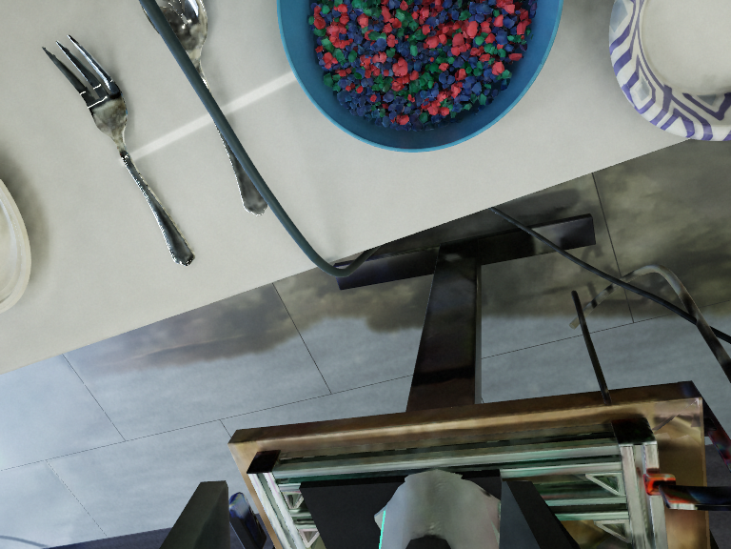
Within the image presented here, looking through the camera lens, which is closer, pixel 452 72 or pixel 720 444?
pixel 452 72

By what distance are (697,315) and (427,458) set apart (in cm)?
40.1

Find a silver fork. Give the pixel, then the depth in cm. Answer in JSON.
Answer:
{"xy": [103, 111], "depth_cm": 44.8}

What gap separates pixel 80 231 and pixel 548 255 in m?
1.11

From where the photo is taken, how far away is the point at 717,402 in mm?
1392

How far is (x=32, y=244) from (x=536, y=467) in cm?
61.0

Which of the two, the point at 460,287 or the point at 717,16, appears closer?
the point at 717,16

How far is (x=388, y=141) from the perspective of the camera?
352 millimetres

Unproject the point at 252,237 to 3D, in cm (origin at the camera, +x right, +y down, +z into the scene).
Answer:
(-10.7, -3.5, 47.6)

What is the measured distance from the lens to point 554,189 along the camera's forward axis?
1.24 metres

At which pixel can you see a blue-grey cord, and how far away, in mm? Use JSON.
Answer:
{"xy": [207, 100], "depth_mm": 341}

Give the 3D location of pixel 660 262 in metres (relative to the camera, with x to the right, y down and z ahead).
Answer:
(0.740, -0.030, 1.263)

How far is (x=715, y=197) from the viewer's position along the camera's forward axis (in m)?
1.17

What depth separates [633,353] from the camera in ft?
4.53

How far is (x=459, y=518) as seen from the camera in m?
0.56

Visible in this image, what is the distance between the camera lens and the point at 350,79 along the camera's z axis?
0.35m

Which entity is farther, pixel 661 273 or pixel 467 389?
pixel 661 273

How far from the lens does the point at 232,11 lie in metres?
0.39

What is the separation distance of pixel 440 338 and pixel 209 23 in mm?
595
